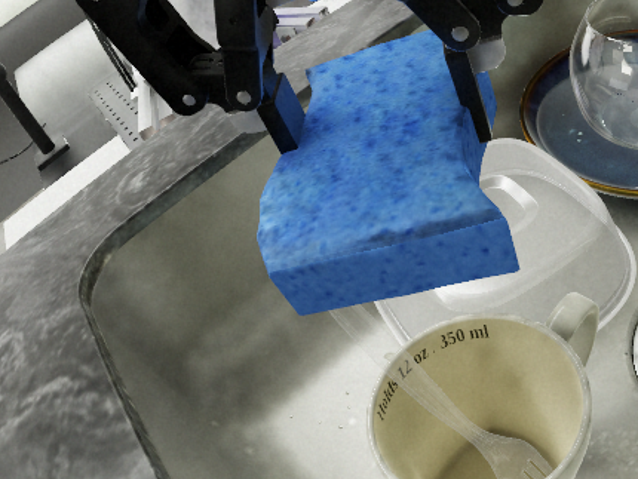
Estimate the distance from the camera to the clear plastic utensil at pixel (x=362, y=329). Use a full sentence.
The depth of the clear plastic utensil at pixel (x=362, y=329) is 237 millimeters.
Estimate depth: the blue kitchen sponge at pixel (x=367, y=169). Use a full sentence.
The distance from the camera to the blue kitchen sponge at pixel (x=367, y=169) is 173 millimeters.
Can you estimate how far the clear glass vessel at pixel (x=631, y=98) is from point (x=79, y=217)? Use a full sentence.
Point (x=79, y=217) and the clear glass vessel at pixel (x=631, y=98) sit about 390 millimeters from each other.
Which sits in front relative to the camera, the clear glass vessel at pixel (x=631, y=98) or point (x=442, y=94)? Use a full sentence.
The clear glass vessel at pixel (x=631, y=98) and point (x=442, y=94) differ in depth, and the closer of them is point (x=442, y=94).
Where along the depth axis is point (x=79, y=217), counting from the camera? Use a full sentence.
Seen from the camera, point (x=79, y=217) lies at a depth of 370 millimeters.
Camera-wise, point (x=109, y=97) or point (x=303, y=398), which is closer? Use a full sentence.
Looking at point (x=109, y=97) and point (x=303, y=398), the camera sits closer to point (x=303, y=398).
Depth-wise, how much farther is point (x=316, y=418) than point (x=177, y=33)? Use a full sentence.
With point (x=177, y=33) set to zero depth, point (x=316, y=418) sits at 177 millimeters.
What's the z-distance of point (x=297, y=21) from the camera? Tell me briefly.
The z-distance from the camera to point (x=297, y=21) is 640 millimeters.
